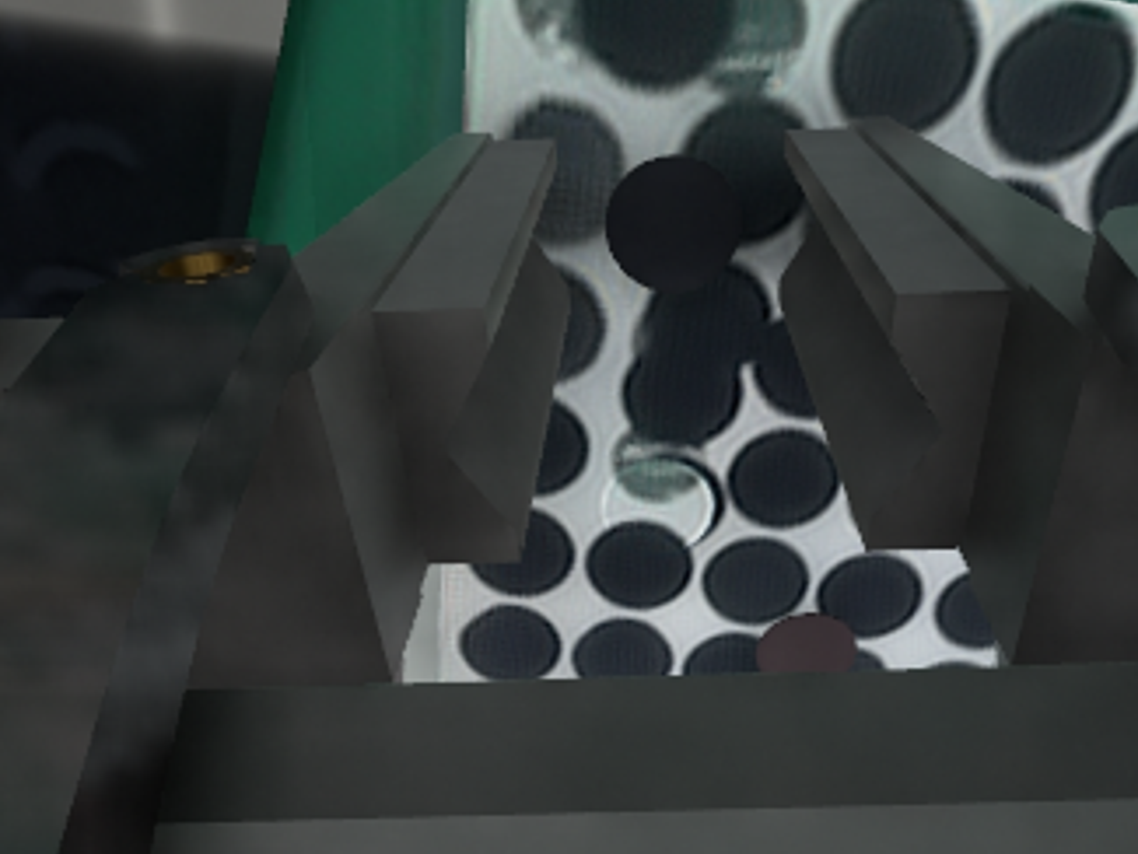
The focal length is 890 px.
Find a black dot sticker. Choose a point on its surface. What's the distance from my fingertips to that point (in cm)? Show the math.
Where the fingertips would meet: at (672, 225), depth ≈ 10.9 cm
Black dot sticker: at (681, 218), depth ≈ 11.3 cm
Forward = object depth − fingertip depth = 11.3 − 10.9 = 0.4 cm
Right of the fingertips ≈ 0.1 cm
Down from the fingertips ≈ -0.2 cm
Distance = √(forward² + right² + down²) = √(0.4² + 0.1² + (-0.2)²) = 0.5 cm
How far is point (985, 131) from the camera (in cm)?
11.1
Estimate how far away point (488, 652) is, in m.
0.156
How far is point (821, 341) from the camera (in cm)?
9.2
